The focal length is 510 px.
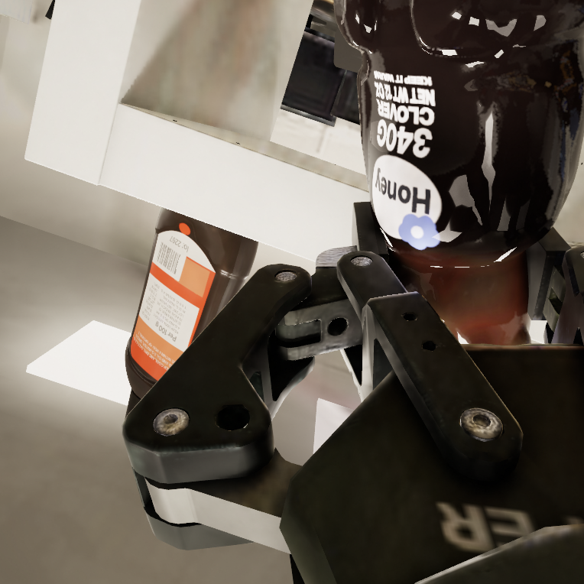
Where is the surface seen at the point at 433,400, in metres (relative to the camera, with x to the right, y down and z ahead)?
(0.022, 0.017, 0.078)

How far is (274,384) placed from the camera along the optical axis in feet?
0.401

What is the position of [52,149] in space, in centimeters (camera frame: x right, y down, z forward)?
(-11.0, -6.6, 24.1)

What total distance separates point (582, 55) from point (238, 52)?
1.020ft

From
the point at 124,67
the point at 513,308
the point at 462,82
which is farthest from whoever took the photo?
the point at 124,67

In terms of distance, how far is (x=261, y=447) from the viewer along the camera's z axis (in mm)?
82

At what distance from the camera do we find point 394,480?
0.243 feet

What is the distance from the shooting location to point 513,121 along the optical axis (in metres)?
0.104

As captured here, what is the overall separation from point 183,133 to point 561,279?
17.2cm

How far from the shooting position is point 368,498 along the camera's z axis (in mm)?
72

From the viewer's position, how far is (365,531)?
0.223ft

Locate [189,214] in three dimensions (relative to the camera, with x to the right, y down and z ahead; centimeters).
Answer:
(-4.8, -3.6, 24.1)

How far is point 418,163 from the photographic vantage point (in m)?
0.122

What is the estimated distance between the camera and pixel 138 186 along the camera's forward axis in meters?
0.241

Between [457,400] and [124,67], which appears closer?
[457,400]

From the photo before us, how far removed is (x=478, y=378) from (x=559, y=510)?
0.021 meters

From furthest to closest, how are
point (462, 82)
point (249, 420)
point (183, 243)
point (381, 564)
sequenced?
1. point (183, 243)
2. point (462, 82)
3. point (249, 420)
4. point (381, 564)

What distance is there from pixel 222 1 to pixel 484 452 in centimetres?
31.8

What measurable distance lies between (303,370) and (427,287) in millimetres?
40

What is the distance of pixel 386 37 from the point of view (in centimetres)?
11.5

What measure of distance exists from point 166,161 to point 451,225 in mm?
155

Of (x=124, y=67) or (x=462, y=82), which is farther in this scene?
(x=124, y=67)

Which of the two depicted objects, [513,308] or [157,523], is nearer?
[157,523]
